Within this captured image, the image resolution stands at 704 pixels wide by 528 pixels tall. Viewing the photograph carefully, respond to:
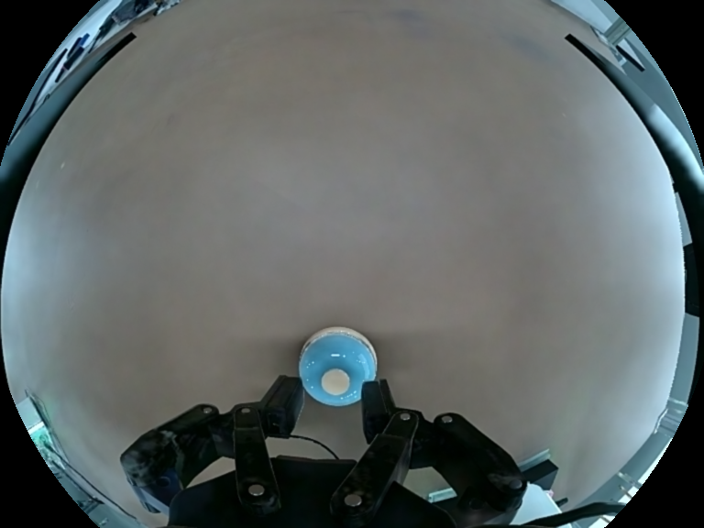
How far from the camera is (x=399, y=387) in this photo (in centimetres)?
20.2

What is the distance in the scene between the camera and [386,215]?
0.210 meters

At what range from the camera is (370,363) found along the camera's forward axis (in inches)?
7.03

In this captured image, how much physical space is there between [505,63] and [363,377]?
0.416 m

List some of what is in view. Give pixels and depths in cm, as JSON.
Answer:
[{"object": "blue bell", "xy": [327, 377], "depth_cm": 16.2}]

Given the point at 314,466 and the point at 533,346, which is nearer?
the point at 314,466

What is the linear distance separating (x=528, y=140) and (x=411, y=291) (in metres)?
0.226

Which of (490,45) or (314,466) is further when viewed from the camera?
(490,45)

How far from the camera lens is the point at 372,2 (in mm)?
227

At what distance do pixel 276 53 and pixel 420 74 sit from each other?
174 mm

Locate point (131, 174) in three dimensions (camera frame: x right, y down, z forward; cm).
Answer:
(-27.3, -11.1, 21.3)

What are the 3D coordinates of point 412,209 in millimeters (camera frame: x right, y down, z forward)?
(52, -47, 210)

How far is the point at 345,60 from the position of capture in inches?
8.65

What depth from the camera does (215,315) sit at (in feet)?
0.672

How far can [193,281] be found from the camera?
8.13 inches

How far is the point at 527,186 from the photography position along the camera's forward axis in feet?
0.697

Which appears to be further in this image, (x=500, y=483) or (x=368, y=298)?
(x=368, y=298)

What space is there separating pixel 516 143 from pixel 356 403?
314 mm
